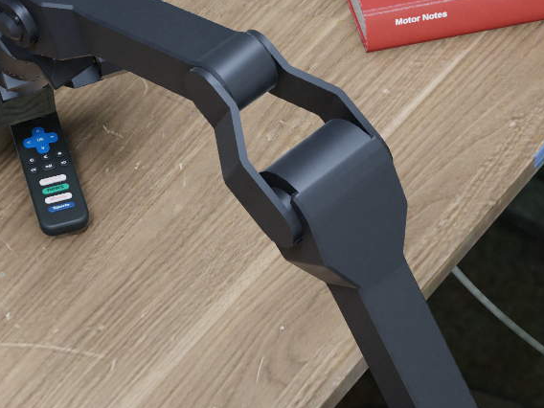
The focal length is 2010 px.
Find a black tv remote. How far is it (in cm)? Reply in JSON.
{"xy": [57, 171], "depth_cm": 160.5}
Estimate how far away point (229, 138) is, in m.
1.180
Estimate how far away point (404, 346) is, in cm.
120.1
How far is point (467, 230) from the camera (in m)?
1.555
